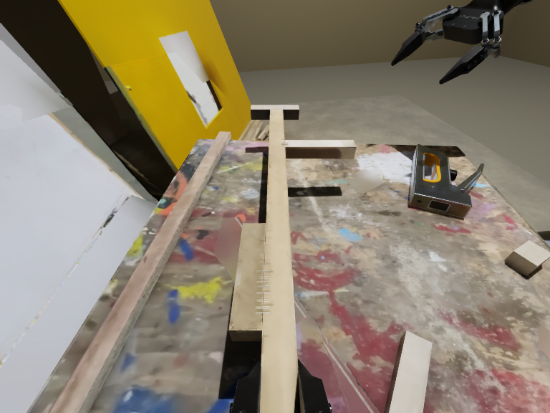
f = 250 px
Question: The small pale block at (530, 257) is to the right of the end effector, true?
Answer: yes

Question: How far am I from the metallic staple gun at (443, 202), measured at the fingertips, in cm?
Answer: approximately 32.8 cm

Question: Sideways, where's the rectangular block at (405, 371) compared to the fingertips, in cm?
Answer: right by 10.9 cm

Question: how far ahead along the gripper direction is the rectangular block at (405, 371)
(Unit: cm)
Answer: approximately 3.6 cm

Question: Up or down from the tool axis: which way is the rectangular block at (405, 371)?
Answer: down

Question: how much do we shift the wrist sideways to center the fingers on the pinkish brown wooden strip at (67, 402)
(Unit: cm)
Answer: left by 17.6 cm

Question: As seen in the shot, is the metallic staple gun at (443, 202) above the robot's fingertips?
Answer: yes

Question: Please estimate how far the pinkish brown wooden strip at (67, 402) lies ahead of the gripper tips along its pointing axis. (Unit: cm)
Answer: approximately 3.2 cm

